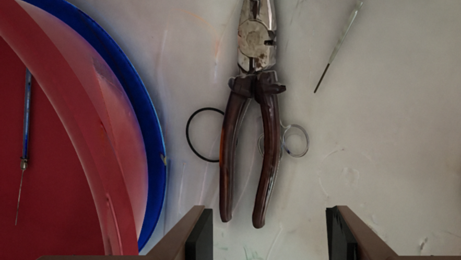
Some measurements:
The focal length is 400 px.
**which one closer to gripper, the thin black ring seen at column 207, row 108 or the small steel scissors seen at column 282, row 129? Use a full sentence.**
The jaws are nearer to one of the thin black ring seen at column 207, row 108 and the small steel scissors seen at column 282, row 129, namely the small steel scissors.

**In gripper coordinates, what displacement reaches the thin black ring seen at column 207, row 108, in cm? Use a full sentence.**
In the tool frame, the offset from the fingertips to the thin black ring seen at column 207, row 108 is 5.0 centimetres to the left, 4.5 centimetres up and 17.5 centimetres forward.

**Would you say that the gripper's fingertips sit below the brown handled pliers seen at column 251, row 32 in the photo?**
Yes.

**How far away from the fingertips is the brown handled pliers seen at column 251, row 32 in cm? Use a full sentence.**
The brown handled pliers seen at column 251, row 32 sit 16.9 centimetres from the gripper's fingertips.

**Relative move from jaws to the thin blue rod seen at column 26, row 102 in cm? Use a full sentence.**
From the current fingertip position, the thin blue rod seen at column 26, row 102 is reached by moving 22.5 centimetres to the left, 4.9 centimetres up and 22.6 centimetres forward.

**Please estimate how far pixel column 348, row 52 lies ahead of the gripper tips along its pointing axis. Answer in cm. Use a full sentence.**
Projected onto the approach axis, the distance from the fingertips to pixel column 348, row 52 comes to 13.4 centimetres.

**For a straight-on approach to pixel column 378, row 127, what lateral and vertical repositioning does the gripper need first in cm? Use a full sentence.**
Centering the claw on pixel column 378, row 127 means moving it 7.8 centimetres to the right and 3.2 centimetres up.

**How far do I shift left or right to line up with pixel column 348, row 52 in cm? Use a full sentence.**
For the fingers to line up with pixel column 348, row 52, the hand should shift 5.5 centimetres to the right.

